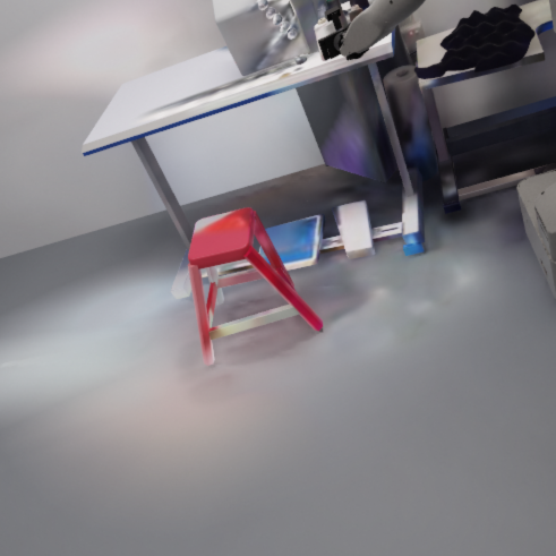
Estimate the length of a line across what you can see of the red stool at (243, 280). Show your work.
Physical size ≈ 44.3 cm
Endpoints: (222, 214), (258, 325)
Size in the image = sqrt((258 - 222)^2 + (325 - 214)^2) = 117 px
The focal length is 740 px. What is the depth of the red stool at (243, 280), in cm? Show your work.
Depth = focal length * physical size / size in the image = 740 * 44.3 / 117 = 280.2 cm
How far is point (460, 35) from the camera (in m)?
2.856
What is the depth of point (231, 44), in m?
2.585
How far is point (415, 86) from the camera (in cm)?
297.4
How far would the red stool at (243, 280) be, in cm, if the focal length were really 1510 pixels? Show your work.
Depth = focal length * physical size / size in the image = 1510 * 44.3 / 117 = 571.7 cm
